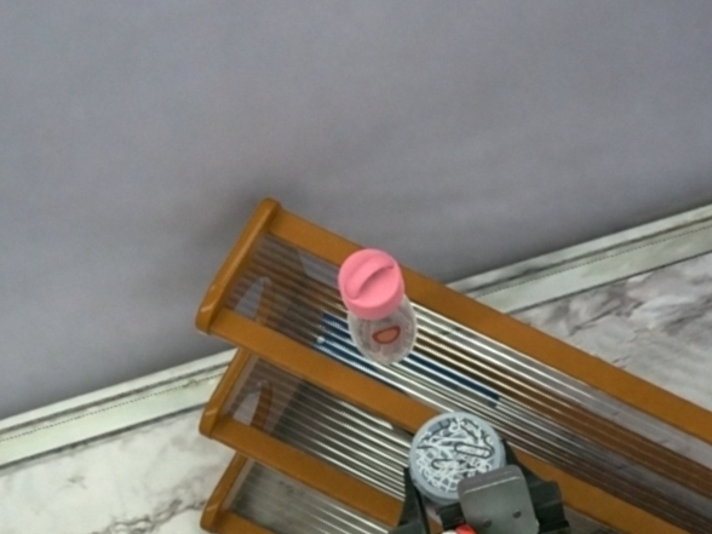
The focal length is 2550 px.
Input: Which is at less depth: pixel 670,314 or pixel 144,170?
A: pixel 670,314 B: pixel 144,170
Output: B
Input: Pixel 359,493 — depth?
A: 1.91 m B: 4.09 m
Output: A
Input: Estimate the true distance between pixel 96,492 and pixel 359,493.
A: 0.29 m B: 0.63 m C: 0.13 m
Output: A
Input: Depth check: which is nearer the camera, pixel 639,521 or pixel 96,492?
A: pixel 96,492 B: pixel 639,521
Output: B
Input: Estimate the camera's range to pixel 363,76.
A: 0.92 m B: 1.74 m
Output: B
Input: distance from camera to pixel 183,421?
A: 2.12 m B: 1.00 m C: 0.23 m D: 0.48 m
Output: A
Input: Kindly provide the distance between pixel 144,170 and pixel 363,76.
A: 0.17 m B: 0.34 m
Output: A
